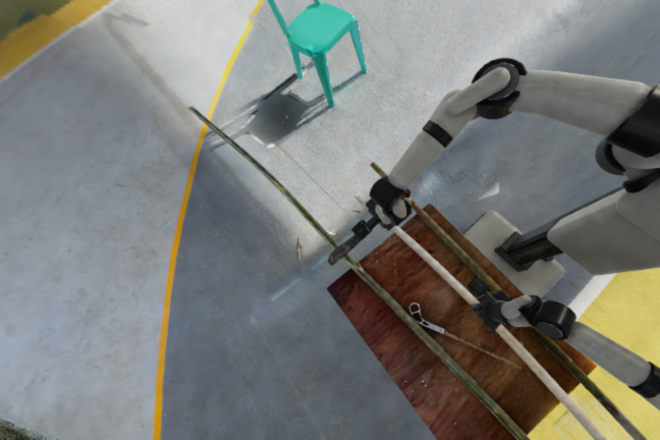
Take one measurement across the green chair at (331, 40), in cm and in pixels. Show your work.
True span ≈ 52.1 cm
Opposite edges: (292, 56), (359, 29)
Apparent span = √((359 - 292)² + (56 - 29)²) = 72 px
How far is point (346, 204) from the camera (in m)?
1.759
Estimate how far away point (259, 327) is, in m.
1.586
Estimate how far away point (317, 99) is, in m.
2.066
